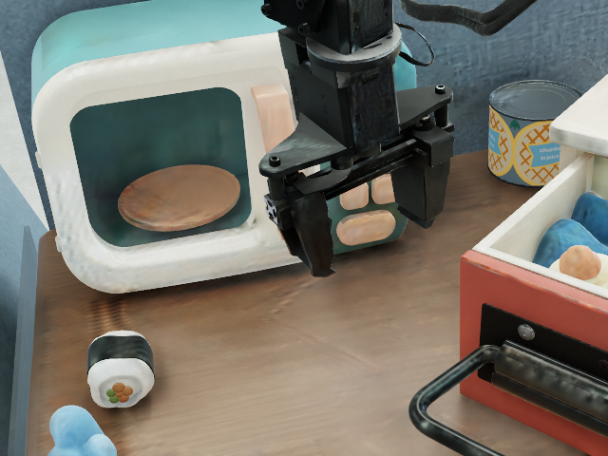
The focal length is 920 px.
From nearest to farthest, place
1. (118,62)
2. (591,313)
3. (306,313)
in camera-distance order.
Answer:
1. (591,313)
2. (118,62)
3. (306,313)

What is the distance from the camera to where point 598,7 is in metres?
0.651

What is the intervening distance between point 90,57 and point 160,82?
1.54 inches

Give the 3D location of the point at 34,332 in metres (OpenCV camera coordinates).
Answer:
(-0.160, 0.062, 0.544)

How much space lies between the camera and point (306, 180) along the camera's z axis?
1.285 feet

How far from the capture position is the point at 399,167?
0.437 metres

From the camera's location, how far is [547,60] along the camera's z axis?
664mm

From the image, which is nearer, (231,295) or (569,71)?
(231,295)

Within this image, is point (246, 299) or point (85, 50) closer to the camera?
point (85, 50)

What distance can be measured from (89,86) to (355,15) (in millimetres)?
181

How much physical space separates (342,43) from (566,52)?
0.356 m

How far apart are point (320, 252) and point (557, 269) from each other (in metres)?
0.112

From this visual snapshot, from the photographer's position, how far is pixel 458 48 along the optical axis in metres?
0.644

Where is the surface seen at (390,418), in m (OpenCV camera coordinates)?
(0.043, 0.094, 0.455)

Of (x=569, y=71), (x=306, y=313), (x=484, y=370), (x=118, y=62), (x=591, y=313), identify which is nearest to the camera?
(x=591, y=313)

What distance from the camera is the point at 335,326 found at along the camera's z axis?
0.520 metres

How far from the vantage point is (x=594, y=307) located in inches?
15.06

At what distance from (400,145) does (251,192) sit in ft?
0.476

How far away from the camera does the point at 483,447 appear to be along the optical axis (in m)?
0.380

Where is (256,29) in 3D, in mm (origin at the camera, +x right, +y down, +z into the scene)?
(-26, -109, 506)

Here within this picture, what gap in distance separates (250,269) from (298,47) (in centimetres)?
20.4

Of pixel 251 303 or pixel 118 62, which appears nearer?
pixel 118 62

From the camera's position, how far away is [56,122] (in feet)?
1.585
